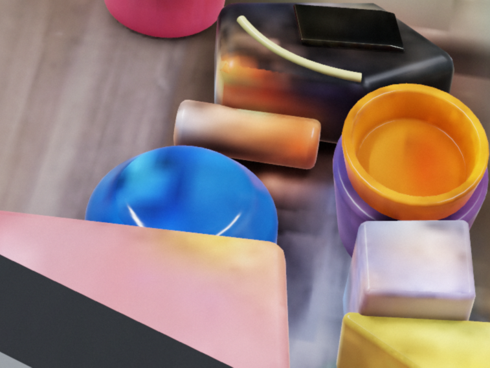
Query: Please work out how wide the lilac toy brick seen at x=419, y=283 is.
A) 47 mm
B) 10 mm
C) 22 mm
D) 100 mm
Result: A
Query: From this vantage point, how far off is the small orange cylinder?
A) 794 mm
B) 461 mm
Result: A
Query: what is distance of the lilac toy brick seen at x=419, y=283 to the camera
A) 709 mm
B) 1012 mm
C) 1443 mm
Result: A
